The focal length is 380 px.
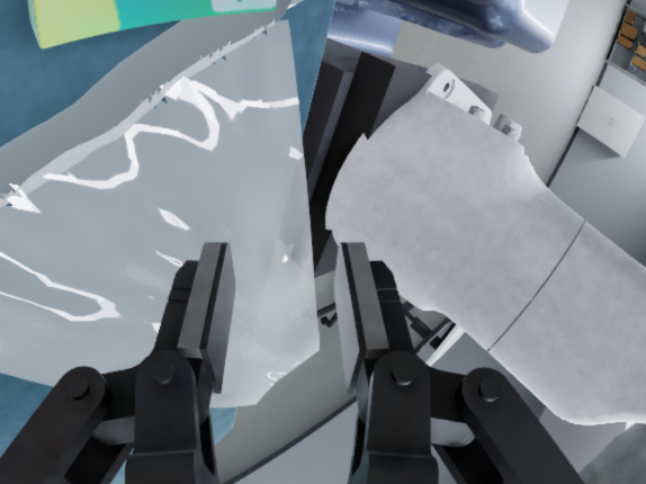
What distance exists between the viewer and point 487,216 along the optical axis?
20.5cm

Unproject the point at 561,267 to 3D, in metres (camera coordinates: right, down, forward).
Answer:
(0.131, 0.015, 0.183)

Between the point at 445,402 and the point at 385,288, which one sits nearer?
the point at 445,402

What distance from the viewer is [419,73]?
0.23 meters

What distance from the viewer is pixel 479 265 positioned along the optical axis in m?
0.20

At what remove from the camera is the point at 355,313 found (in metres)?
0.09

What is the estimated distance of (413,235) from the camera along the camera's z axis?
228 mm

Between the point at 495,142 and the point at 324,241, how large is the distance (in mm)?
138

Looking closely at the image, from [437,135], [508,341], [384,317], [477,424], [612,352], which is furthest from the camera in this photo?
[437,135]

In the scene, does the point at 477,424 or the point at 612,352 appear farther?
the point at 612,352

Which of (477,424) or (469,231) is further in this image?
(469,231)

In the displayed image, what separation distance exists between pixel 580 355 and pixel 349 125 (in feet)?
0.64

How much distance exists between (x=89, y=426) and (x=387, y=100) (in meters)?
0.22

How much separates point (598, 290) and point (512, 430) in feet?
0.51

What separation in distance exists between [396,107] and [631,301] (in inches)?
7.26

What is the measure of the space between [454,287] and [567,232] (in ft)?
0.25

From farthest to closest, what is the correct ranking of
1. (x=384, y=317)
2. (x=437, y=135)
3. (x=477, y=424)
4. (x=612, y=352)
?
(x=437, y=135) > (x=612, y=352) > (x=384, y=317) > (x=477, y=424)

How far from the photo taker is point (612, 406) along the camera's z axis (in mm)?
156

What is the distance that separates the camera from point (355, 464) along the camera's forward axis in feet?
0.25

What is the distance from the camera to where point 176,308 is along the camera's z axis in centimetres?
8.9

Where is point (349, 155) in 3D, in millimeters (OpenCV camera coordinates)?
(17, -54, 237)

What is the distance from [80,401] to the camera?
62mm

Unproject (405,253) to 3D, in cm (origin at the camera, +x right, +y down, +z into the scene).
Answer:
(5.2, 0.8, 23.6)
